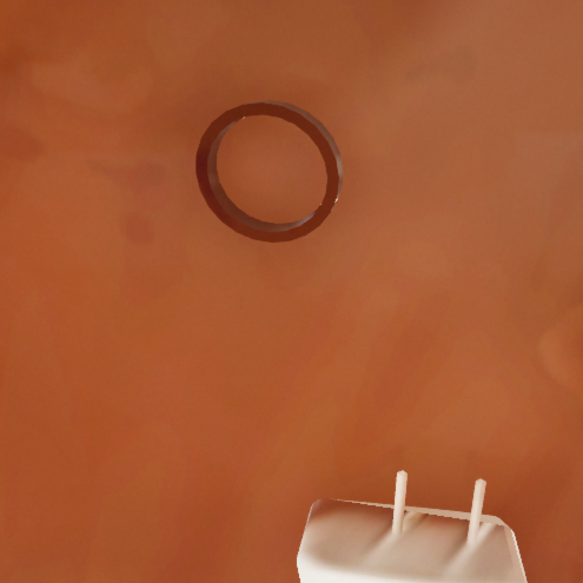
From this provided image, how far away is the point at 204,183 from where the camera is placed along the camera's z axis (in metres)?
0.109

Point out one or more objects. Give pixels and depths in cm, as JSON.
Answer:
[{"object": "dark reddish-brown ring", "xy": [206, 152], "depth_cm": 10.7}]

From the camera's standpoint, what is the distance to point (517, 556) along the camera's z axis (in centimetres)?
11.4

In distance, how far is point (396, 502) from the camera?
0.117 metres

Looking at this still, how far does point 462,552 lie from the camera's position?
11.4 cm

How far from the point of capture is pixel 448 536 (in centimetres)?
11.8
